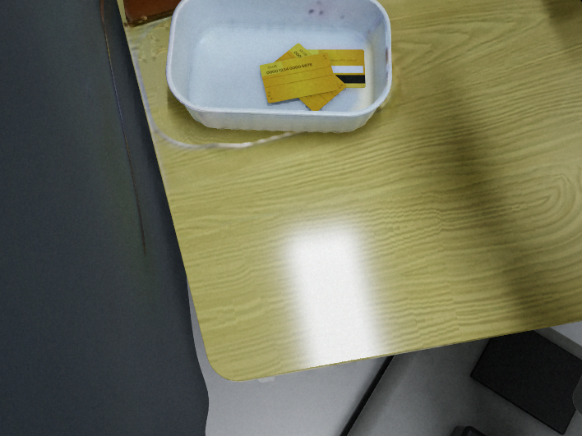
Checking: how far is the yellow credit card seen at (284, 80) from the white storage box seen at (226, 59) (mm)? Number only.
81
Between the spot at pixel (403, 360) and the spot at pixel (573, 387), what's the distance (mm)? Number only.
328
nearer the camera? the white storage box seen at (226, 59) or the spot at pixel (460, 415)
white storage box seen at (226, 59)
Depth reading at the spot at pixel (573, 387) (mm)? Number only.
1127
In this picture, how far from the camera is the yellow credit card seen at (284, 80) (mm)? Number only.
712
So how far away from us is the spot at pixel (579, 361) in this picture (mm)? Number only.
1143
